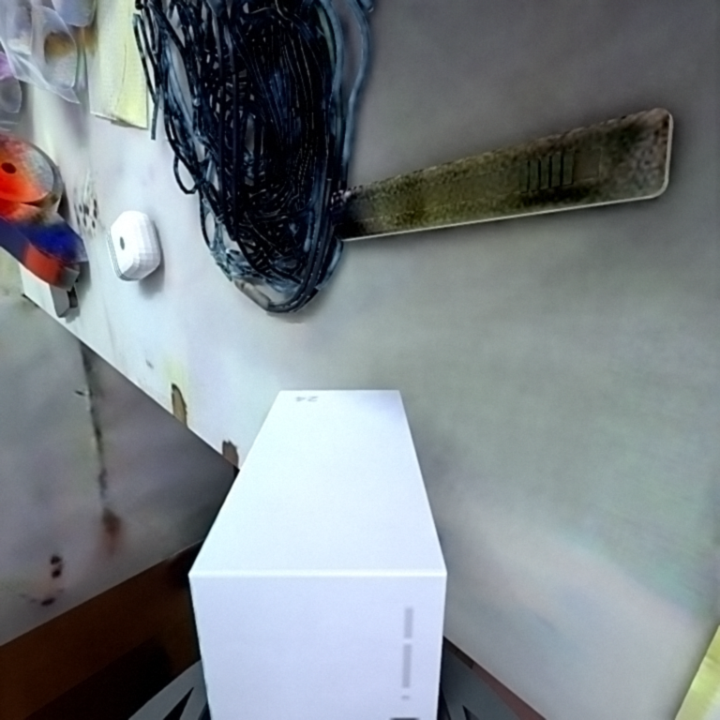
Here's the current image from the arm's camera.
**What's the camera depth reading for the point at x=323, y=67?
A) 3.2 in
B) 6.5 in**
B

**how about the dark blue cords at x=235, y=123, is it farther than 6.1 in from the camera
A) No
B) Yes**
B

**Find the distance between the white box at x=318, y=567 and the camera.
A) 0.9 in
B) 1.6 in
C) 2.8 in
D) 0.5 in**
C

